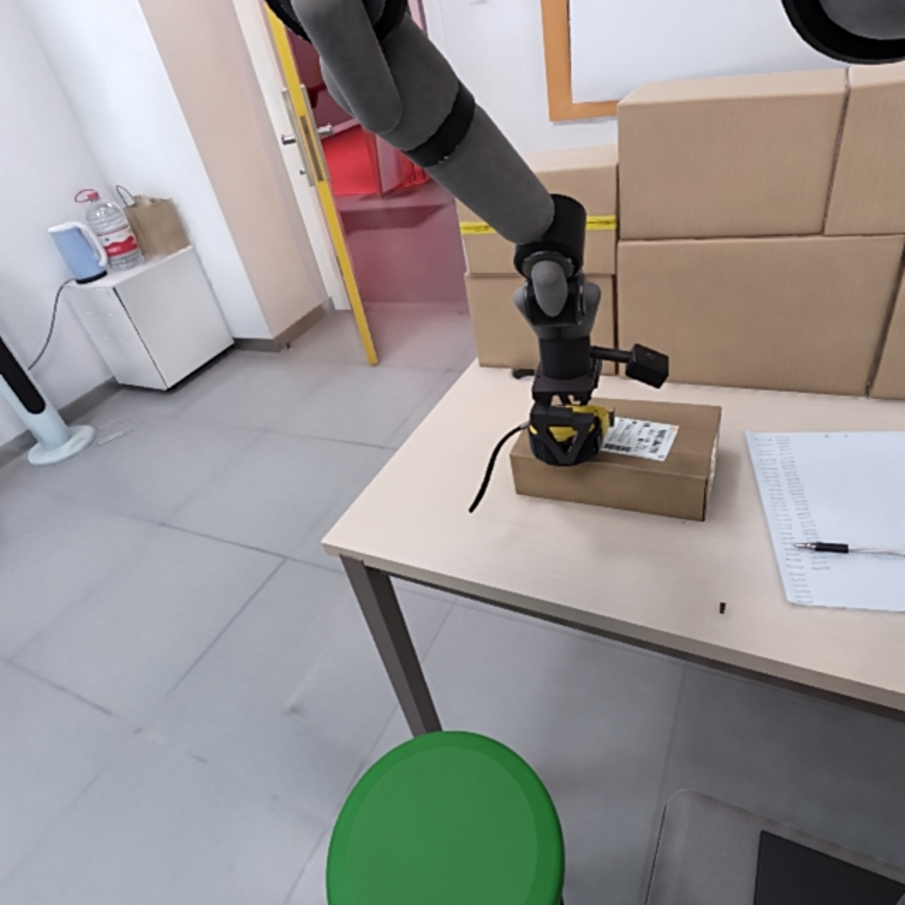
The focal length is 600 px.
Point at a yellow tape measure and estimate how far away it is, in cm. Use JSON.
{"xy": [539, 448], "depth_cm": 71.4}
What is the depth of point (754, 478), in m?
0.762
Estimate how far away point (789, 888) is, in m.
0.860
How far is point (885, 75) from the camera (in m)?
0.675
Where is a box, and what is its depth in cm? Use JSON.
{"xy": [750, 177], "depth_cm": 76.1}
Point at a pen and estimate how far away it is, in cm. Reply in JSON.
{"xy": [874, 549], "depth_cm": 63.0}
